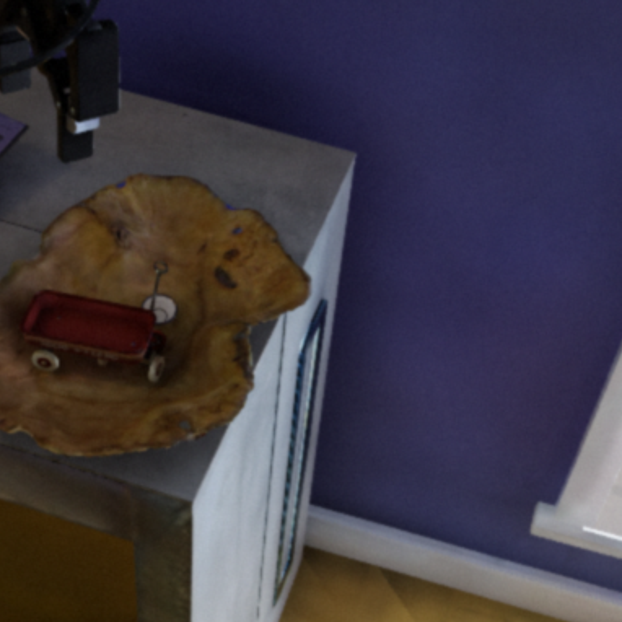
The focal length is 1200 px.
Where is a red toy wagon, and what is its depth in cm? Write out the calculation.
Position in the image: (43, 315)
Edges: (23, 316), (156, 320)
Size in the image = √((156 − 23)² + (320 − 316)²) = 133 px
True size ≈ 10.3 cm
Distance from the camera = focal length × true size / size in the image = 1200 × 10.3 / 133 = 92.9 cm
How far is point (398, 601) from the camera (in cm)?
170.5
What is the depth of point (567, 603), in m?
1.68
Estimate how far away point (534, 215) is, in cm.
123.7
